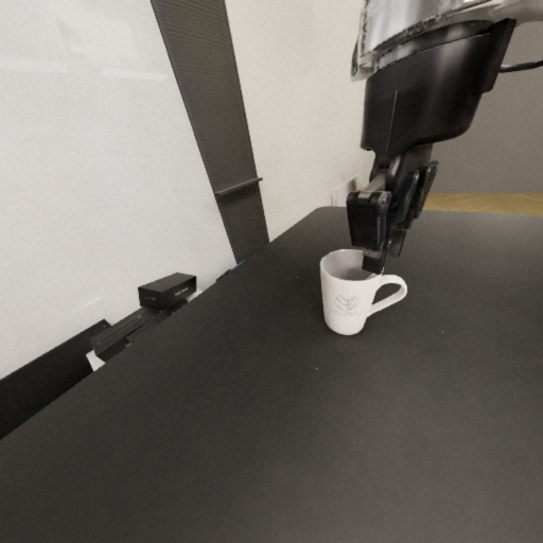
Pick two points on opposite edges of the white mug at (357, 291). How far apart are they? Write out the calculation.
True span ~ 12.5 cm
Opposite edges: (328, 253), (373, 312)
Span in the image = sqrt((373 - 328)**2 + (312 - 253)**2) = 74 px
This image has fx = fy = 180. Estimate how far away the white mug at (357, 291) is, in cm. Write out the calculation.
Depth = focal length * true span / span in the image = 180 * 12.5 / 74 = 30.4 cm
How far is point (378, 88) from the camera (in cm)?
12.7
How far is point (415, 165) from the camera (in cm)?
15.5
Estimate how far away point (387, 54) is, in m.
0.119
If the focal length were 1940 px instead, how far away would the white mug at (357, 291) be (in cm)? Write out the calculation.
Depth = focal length * true span / span in the image = 1940 * 12.5 / 74 = 327.7 cm
